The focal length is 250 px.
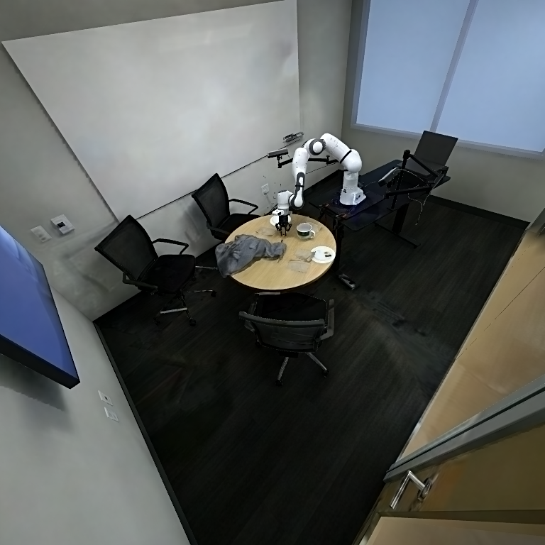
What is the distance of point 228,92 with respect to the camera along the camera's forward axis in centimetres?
232.8

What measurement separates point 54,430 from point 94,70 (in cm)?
209.0

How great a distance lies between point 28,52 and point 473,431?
106.49 inches

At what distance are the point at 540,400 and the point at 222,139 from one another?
2746 millimetres

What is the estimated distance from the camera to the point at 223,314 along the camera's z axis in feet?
8.24

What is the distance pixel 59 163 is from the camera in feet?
5.86

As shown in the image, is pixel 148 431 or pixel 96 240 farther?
pixel 96 240

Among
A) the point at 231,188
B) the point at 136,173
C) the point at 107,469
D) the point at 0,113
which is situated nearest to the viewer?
the point at 107,469

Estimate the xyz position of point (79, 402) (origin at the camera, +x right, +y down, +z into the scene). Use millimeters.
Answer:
(-999, 669, 1306)

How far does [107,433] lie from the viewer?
4.450 ft

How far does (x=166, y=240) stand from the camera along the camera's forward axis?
7.914ft

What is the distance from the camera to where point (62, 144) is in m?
1.75

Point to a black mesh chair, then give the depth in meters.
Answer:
(143,273), 2.337 meters

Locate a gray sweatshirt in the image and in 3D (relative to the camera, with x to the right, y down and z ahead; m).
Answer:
[235,253], at (-0.271, -0.140, 1.876)

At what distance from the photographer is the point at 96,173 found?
1937 mm

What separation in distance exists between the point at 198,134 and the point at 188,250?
3.950ft

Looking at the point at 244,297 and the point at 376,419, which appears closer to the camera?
the point at 376,419

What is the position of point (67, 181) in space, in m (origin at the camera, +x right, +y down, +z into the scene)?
(-1.513, -0.671, 1.861)

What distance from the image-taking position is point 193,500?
1565 mm
